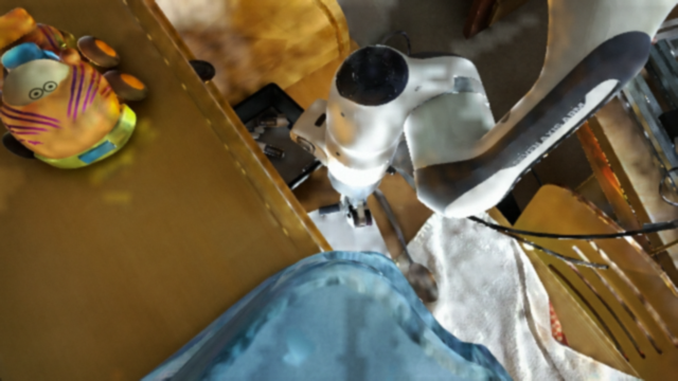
**Question:** please estimate depth for the silver spoon at (416, 277)
Use mm.
**Answer:** 823 millimeters

**Question:** Okay, the spot at (381, 210) versus the toy at (55, 90): which one's closer to the camera?
**Answer:** the toy at (55, 90)

**Question:** What's the camera's distance to the spot at (506, 314)? Use mm.
**Answer:** 800 millimeters

**Question:** distance from camera to the spot at (345, 165)? Use mm.
**Answer:** 607 millimeters

**Question:** Verify: the spot at (573, 179) has smaller depth from the camera than the spot at (618, 69). True or false?
**Answer:** false

**Question:** how about the spot at (594, 255), is it farther than 1500 millimeters from the camera
True or false?
**Answer:** false

